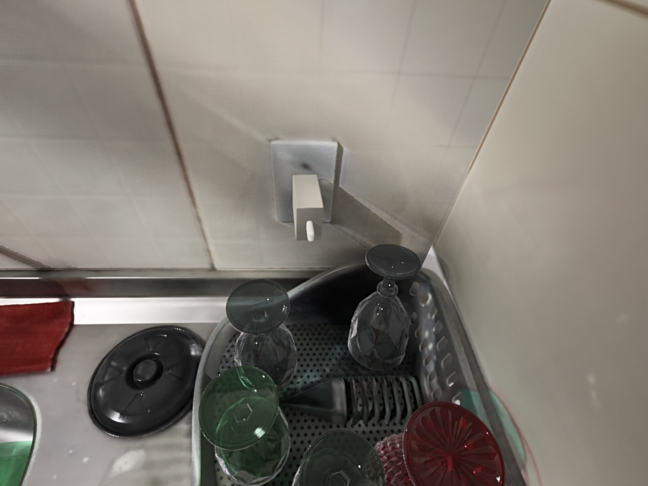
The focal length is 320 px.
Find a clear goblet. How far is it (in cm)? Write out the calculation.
Pixel: (391, 325)
Endpoints: (372, 369), (395, 244)
Size in the image = √((395 - 372)² + (369 - 244)²) = 127 px
Real size ≈ 16.5 cm
Distance = focal length × real size / size in the image = 320 × 16.5 / 127 = 41.6 cm
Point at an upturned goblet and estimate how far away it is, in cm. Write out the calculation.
Pixel: (265, 339)
Endpoints: (237, 339), (290, 331)
Size in the image = √((290 - 237)² + (339 - 331)²) = 54 px
Real size ≈ 6.3 cm
Distance = focal length × real size / size in the image = 320 × 6.3 / 54 = 37.3 cm
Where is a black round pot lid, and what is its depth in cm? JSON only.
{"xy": [140, 381], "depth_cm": 40.4}
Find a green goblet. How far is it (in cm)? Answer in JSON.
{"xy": [247, 433], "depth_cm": 25.3}
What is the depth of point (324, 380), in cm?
43.1
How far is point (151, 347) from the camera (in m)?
0.439
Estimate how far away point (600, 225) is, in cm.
21.0
